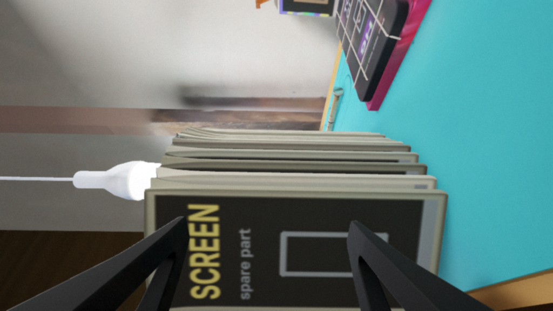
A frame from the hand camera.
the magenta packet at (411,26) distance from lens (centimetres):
15.1
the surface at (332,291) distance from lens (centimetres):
13.1
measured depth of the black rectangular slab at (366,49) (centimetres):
19.4
